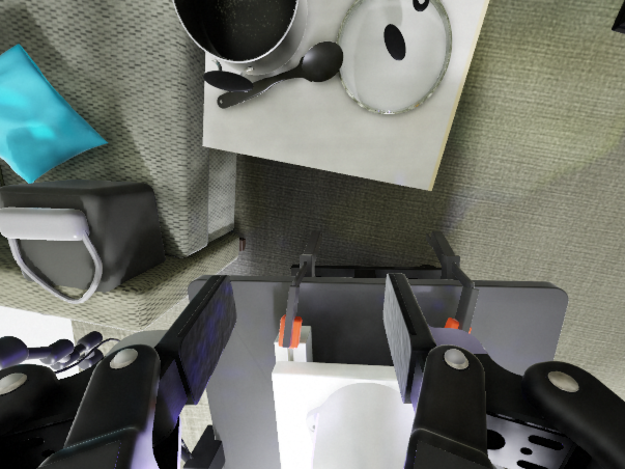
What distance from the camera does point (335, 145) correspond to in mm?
661

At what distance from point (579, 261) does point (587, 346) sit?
1.290 feet

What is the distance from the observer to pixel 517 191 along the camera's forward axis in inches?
39.91

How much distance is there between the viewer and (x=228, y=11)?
63.5 cm

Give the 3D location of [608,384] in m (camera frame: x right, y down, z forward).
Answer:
(1.310, 0.662, 1.113)

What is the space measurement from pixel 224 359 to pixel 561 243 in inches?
48.77

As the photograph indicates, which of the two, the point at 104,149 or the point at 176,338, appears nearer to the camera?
the point at 176,338

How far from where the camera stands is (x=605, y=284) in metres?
1.028

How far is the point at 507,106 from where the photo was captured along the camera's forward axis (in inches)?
37.91

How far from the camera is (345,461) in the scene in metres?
0.302

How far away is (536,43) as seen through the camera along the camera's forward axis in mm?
911

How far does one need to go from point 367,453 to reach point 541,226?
3.677 ft

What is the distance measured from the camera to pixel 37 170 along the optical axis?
768 millimetres

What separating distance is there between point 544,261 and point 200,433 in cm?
189.9

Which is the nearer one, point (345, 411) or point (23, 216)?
point (345, 411)

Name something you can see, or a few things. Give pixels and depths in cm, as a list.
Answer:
- teal cushion (37, 146): 71.3 cm
- clear glass lid (381, 40): 57.1 cm
- black serving spoon (329, 61): 61.2 cm

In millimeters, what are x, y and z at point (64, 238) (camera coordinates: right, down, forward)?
(-479, 12, 603)

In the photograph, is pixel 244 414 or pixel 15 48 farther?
pixel 15 48
